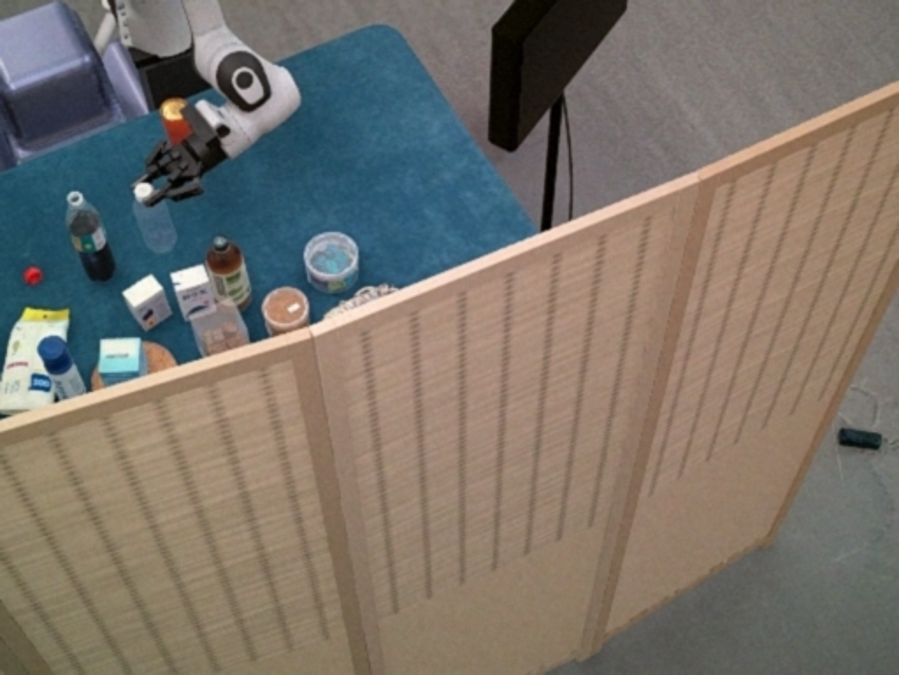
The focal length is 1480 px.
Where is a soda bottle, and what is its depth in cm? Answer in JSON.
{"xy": [92, 227], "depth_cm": 265.0}
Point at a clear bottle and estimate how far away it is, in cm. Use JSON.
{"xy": [158, 231], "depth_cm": 274.1}
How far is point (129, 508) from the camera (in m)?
1.793
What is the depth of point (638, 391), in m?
2.122
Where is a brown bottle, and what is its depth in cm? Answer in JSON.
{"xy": [234, 282], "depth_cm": 266.7}
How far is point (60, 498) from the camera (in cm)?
171.4
